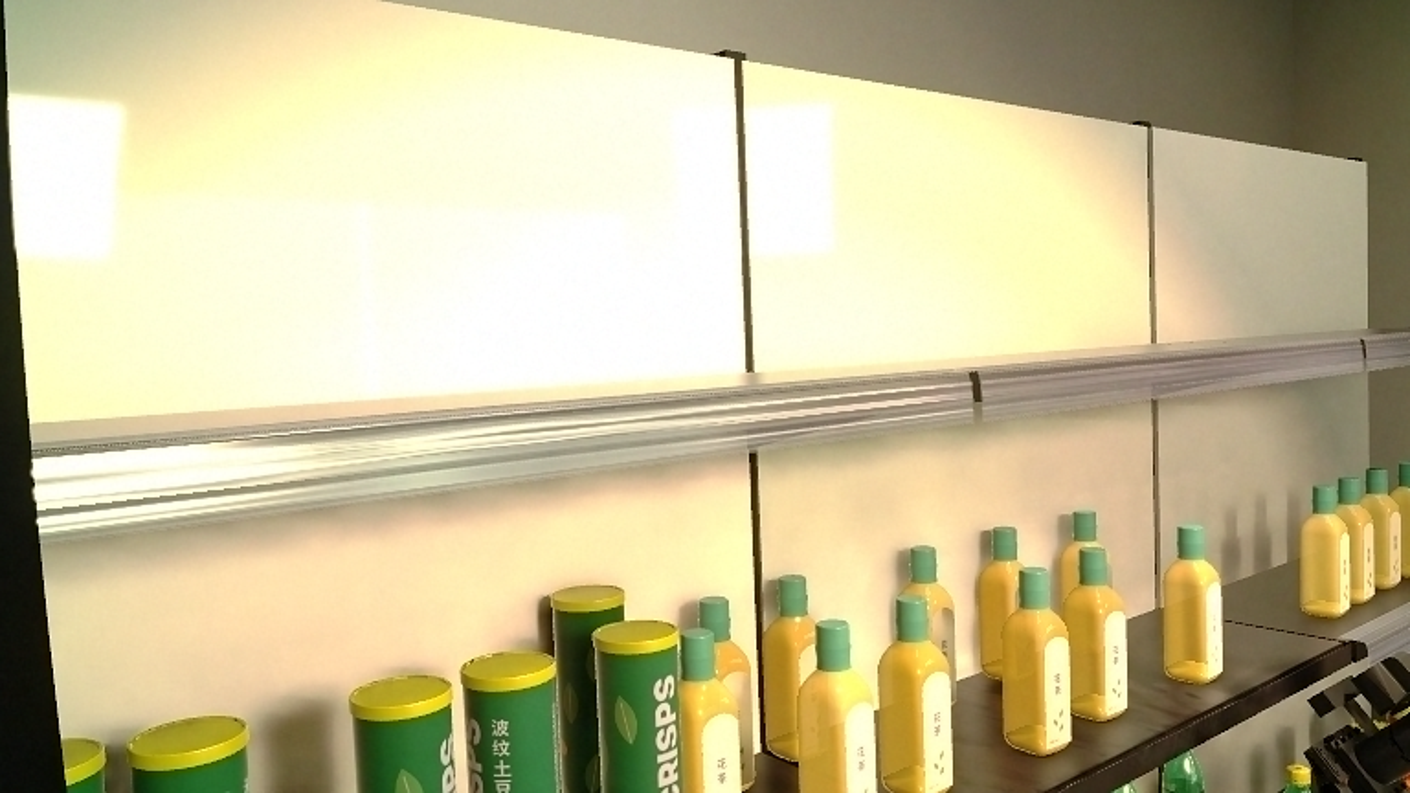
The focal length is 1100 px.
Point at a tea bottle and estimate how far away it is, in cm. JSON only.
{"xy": [1089, 617], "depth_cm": 128.4}
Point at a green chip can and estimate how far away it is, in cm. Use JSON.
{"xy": [656, 740], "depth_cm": 87.8}
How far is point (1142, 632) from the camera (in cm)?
164.9
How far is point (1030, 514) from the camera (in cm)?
155.8
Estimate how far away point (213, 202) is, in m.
0.86
